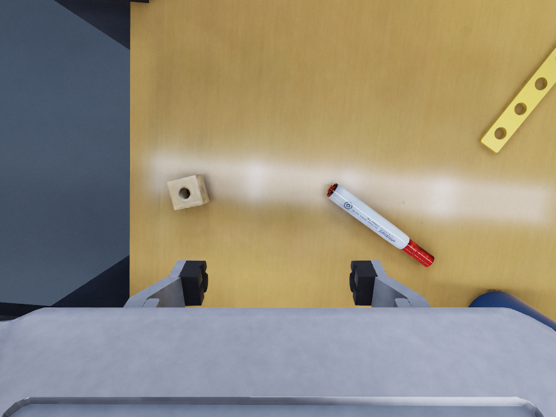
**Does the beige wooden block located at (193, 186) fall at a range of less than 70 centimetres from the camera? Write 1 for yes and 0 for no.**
1

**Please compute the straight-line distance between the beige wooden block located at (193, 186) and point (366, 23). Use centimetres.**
Estimated: 23.5 centimetres.

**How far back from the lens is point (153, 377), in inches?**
3.8 inches.

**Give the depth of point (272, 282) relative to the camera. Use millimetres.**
Roughly 363 millimetres from the viewpoint.

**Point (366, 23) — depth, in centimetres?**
31.4 centimetres from the camera.

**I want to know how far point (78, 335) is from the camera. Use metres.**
Maybe 0.111 metres.

